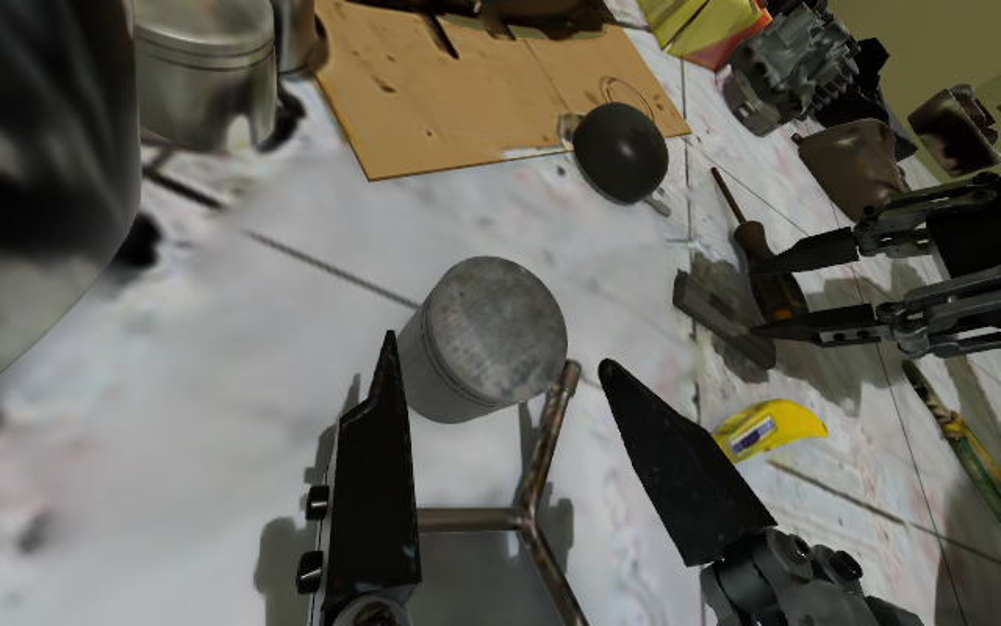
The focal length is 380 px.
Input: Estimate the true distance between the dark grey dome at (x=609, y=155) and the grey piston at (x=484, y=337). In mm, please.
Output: 201
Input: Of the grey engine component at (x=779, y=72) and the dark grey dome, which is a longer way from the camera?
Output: grey engine component
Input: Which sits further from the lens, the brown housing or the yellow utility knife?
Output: brown housing
